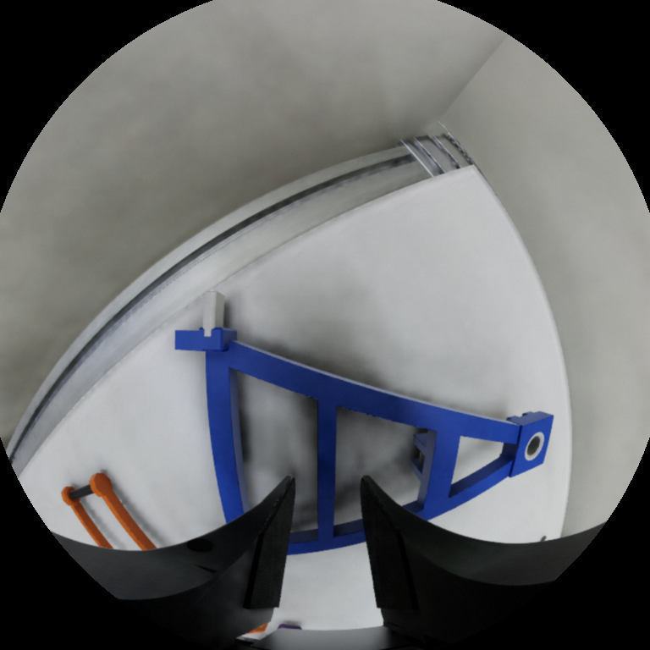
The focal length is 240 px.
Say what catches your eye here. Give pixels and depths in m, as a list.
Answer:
- hanger [107,480]: 0.081 m
- trestle [217,340]: 0.089 m

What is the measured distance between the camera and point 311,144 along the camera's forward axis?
0.135 m

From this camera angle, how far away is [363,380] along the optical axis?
117mm

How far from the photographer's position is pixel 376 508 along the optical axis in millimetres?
68

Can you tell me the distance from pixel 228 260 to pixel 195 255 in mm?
27

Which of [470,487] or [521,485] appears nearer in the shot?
[470,487]

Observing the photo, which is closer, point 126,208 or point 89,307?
point 126,208

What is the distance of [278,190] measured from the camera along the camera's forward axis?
13.2cm

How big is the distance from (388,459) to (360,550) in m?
0.080

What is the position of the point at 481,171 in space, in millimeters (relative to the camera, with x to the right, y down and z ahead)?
(156, -153, 164)

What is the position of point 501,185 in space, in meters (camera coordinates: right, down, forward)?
(0.169, -0.134, 0.155)

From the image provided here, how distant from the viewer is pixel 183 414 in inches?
3.94

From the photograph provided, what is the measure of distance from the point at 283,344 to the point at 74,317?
175mm

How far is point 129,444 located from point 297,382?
0.367 feet

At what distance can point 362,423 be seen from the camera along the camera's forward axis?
0.116m

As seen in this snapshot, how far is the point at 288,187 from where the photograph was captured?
0.437 feet

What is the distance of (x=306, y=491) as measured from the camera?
10.8cm

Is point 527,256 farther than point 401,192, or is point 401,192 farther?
point 527,256
